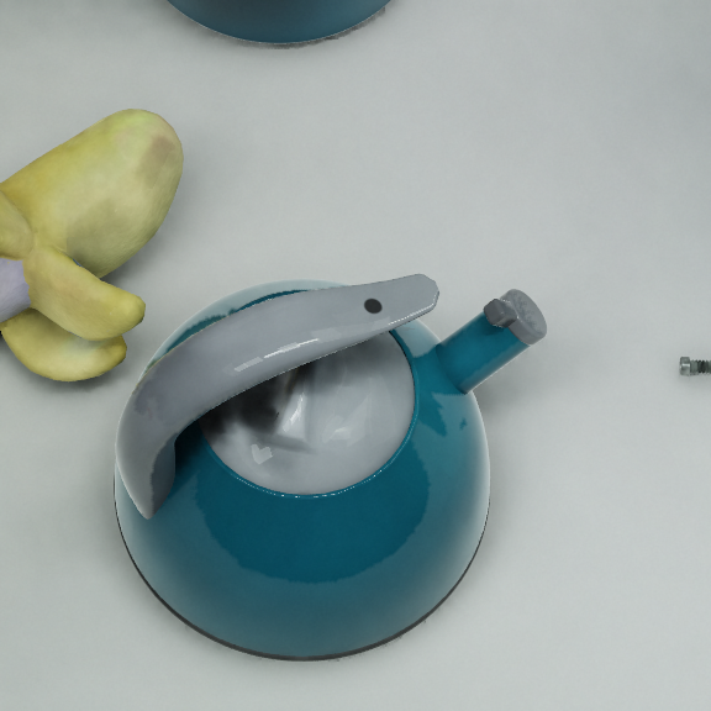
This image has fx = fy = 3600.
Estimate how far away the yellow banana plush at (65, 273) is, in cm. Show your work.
Actual size ≈ 8.8 cm
Endpoints: (39, 373), (107, 116)
Size in pixels = √((107 - 39)² + (373 - 116)²) = 266 px
Distance from the camera = focal length × actual size / size in pixels = 3600 × 8.8 / 266 = 119.1 cm
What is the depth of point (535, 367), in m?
1.21
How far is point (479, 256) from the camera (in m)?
1.23
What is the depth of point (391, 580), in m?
1.13
